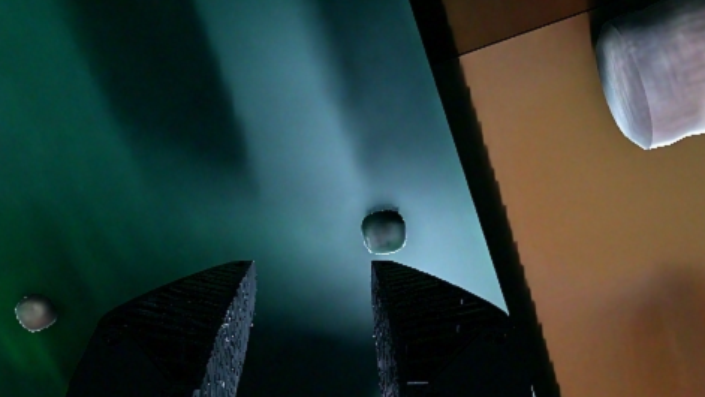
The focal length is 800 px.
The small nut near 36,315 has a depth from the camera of 255 millimetres.
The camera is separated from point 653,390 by 463 millimetres.
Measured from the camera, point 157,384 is 150 millimetres away.
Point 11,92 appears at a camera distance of 234 millimetres.
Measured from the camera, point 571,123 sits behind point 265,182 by 156 millimetres.
